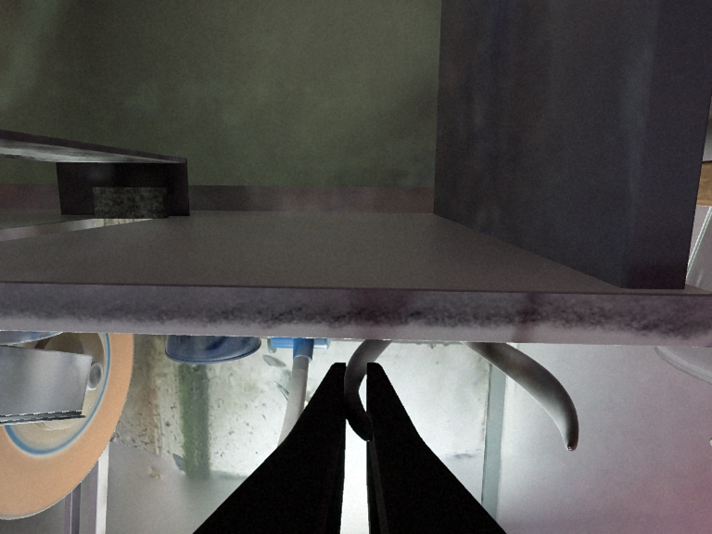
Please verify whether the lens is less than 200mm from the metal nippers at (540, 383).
yep

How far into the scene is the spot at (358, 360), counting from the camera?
~102mm

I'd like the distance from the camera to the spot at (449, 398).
~462mm

